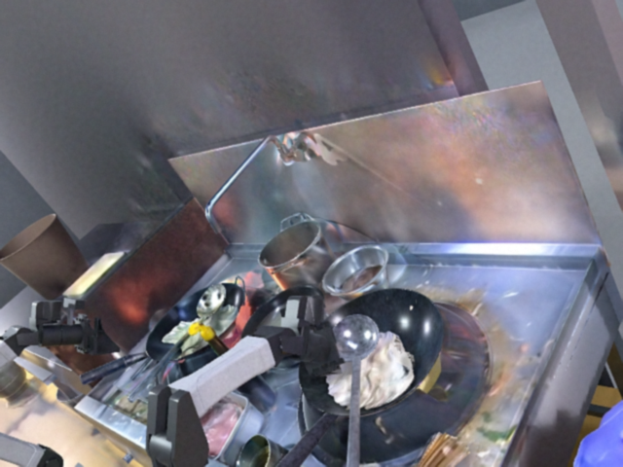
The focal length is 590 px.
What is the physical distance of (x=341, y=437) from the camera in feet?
4.178

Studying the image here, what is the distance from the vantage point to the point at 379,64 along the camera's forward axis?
5.065 feet

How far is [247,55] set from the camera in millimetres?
1817

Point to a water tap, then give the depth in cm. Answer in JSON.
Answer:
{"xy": [284, 153], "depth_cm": 166.7}

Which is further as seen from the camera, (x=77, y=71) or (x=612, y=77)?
(x=77, y=71)

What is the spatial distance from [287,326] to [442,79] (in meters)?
0.746

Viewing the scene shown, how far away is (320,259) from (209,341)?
48.5 cm

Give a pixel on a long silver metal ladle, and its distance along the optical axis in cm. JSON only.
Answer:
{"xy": [347, 331], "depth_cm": 148.4}

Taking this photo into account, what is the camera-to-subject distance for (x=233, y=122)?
2.100 meters

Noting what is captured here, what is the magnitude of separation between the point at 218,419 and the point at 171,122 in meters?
1.255

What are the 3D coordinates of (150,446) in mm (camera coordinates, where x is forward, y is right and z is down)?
(947, -257, 340)

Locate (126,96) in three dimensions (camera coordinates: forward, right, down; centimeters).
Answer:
(241.5, -75.5, -55.7)

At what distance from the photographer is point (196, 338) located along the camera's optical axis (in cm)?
198.3

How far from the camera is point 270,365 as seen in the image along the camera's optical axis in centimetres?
104.6

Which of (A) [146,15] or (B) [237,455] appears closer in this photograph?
(B) [237,455]

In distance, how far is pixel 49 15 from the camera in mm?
2328

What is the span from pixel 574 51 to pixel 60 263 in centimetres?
250.2

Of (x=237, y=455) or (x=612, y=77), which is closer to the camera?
(x=612, y=77)

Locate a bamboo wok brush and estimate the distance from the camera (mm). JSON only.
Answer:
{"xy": [448, 454], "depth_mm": 1136}

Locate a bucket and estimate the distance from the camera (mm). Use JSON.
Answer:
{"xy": [29, 251], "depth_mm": 2669}

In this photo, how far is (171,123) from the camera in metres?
2.347
